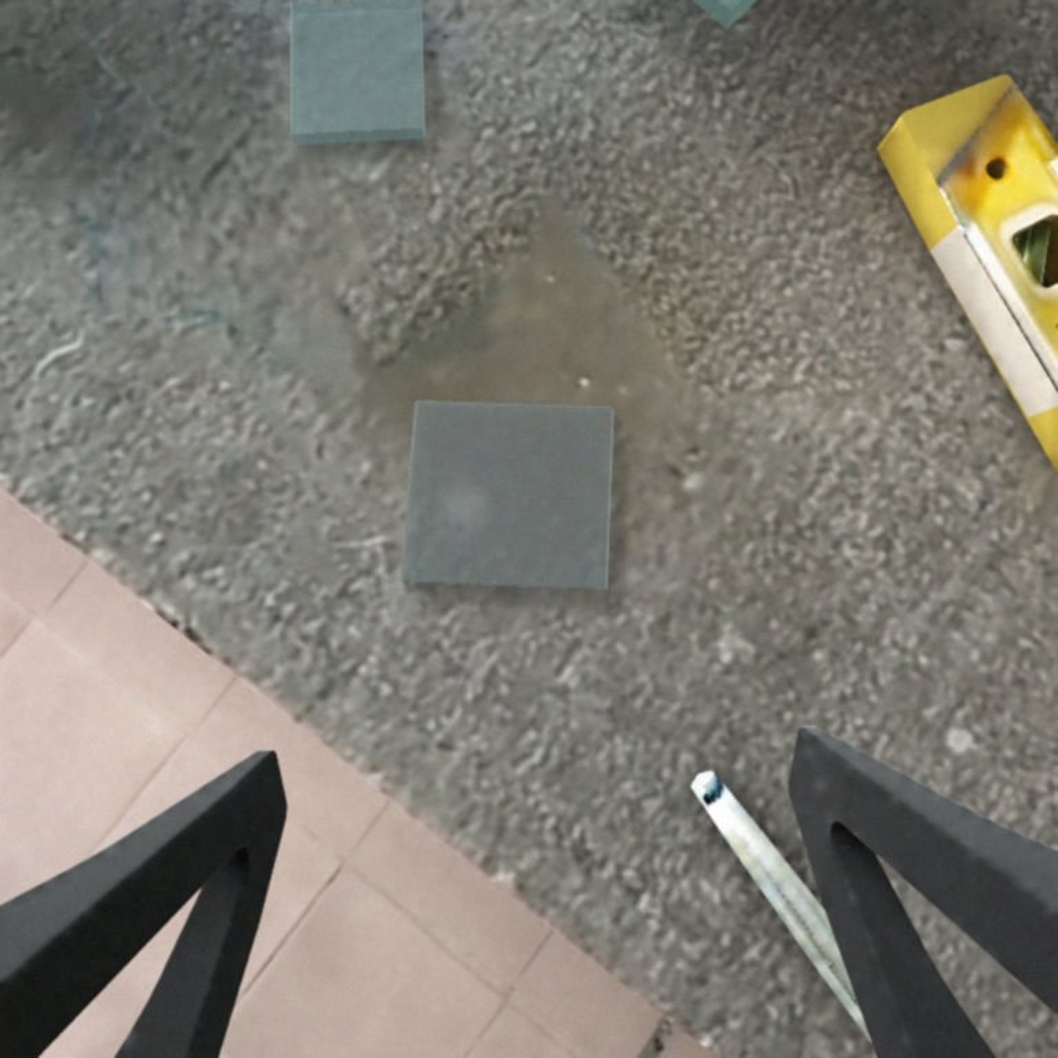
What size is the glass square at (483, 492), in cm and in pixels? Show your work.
Physical size ≈ 6.7 cm
Endpoints: (408, 490), (610, 498)
Size in the image = √((610 − 408)² + (498 − 490)²) = 202 px
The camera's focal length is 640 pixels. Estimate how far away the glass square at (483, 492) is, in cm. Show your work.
Distance from the camera = focal length × physical size ÷ size in the image = 640 × 6.7 ÷ 202 = 21.2 cm
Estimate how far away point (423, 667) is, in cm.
21.2
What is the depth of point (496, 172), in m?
0.23
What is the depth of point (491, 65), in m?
0.23
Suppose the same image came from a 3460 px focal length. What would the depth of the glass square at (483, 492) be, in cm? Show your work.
Distance from the camera = focal length × physical size ÷ size in the image = 3460 × 6.7 ÷ 202 = 114.8 cm
